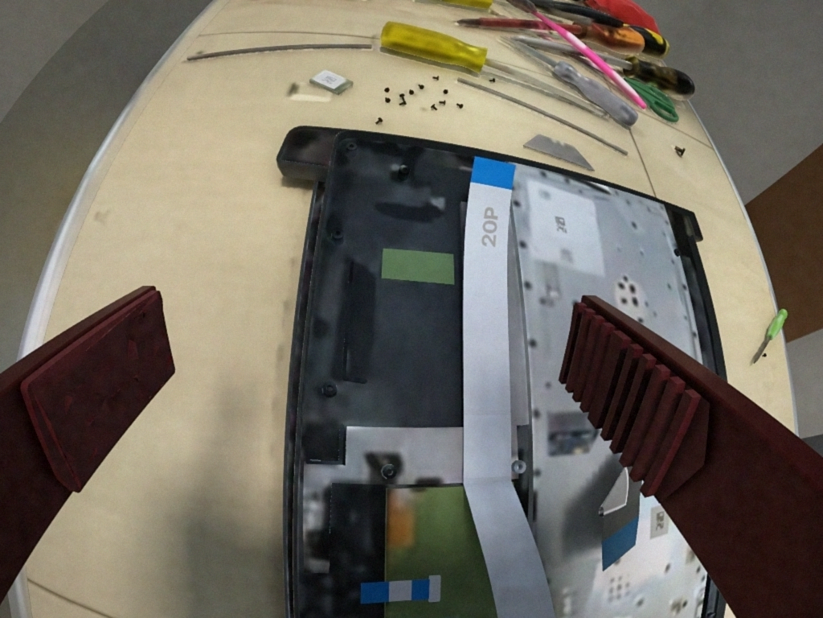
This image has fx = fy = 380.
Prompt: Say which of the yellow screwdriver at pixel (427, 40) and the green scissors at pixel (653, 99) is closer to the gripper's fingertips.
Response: The yellow screwdriver

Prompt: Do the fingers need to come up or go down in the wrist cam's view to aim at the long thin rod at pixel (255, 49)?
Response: Up

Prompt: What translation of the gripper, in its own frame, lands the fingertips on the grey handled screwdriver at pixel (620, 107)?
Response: Right 8.1 inches, then up 4.1 inches, then forward 8.6 inches

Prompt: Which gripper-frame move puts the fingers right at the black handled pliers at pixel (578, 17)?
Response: Right 8.4 inches, then up 8.8 inches, then forward 11.9 inches

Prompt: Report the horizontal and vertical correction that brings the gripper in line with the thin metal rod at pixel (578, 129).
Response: Right 6.1 inches, then up 3.0 inches

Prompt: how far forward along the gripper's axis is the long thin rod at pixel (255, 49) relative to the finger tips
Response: Approximately 8.3 inches

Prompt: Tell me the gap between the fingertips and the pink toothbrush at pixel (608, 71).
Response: Approximately 14.8 inches

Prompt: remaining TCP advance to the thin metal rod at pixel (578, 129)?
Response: Approximately 7.9 inches

